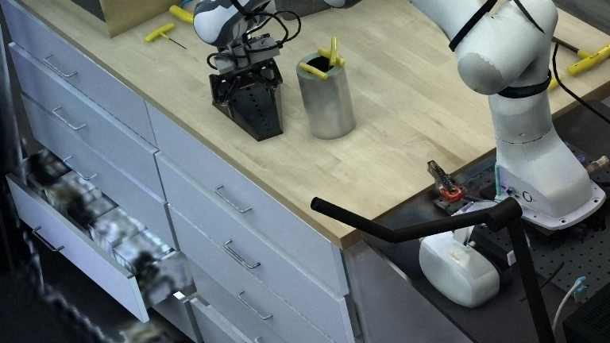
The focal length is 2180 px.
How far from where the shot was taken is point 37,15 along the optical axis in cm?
519.9

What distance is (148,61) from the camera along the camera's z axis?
492.5cm

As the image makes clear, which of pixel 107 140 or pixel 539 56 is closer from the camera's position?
pixel 539 56

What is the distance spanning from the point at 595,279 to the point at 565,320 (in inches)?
8.66

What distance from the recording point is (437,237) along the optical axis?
4029 millimetres

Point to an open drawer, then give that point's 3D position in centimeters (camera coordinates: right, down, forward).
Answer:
(168, 282), at (-32.3, 26.3, 517.6)

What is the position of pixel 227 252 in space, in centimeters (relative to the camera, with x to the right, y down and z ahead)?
(-17.2, 18.1, 484.8)

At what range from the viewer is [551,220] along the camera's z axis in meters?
4.055

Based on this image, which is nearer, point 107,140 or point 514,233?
point 514,233

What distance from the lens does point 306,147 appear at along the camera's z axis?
454.4 cm

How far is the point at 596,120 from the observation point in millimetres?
4382

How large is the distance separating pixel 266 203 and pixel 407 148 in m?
0.319

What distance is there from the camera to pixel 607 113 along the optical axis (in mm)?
4393

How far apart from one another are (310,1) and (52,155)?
100.8cm

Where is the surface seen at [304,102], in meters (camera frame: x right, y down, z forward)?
(-0.001, -0.144, 4.525)

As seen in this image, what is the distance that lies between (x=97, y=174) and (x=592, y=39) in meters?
1.331

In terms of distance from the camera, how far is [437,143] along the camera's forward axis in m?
4.470

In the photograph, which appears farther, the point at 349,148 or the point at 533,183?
the point at 349,148
